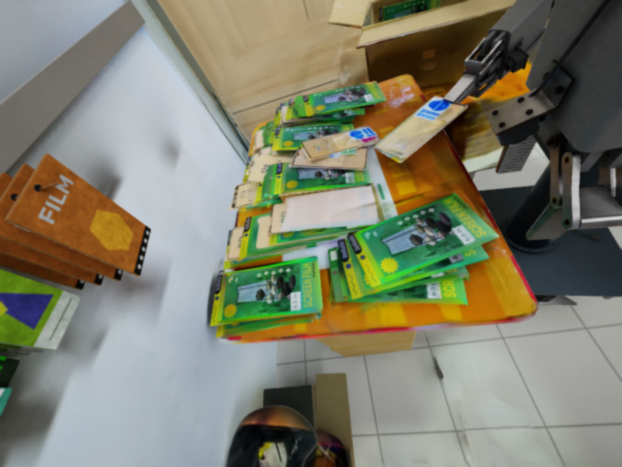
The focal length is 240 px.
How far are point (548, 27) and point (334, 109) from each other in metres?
0.421

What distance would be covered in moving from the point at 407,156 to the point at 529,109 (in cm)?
26.7

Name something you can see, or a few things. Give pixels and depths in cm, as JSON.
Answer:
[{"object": "orange hanging pack", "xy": [73, 220], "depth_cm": 36.4}, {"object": "green package", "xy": [299, 277], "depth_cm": 38.7}, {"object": "beige rectangular package", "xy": [423, 122], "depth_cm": 45.5}, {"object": "white sheet", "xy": [313, 205], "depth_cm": 45.4}]

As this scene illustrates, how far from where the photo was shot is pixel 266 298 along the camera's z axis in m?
0.384

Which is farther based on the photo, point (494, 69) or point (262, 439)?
point (262, 439)

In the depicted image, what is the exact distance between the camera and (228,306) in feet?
1.300

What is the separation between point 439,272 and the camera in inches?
12.66

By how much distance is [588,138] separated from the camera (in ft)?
0.477

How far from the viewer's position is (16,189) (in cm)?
34.7

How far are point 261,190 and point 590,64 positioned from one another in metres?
0.478

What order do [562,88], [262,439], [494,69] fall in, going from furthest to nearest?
[262,439], [494,69], [562,88]

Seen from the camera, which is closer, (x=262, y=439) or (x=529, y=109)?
(x=529, y=109)

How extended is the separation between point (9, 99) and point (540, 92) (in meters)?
0.815

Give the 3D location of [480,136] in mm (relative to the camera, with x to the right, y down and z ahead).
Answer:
(562, -321, 791)

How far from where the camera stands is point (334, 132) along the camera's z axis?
0.557 meters

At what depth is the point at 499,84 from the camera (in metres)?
0.726

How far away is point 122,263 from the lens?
1.386ft

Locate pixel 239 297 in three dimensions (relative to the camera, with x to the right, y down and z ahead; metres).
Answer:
(-0.120, 0.108, 0.399)
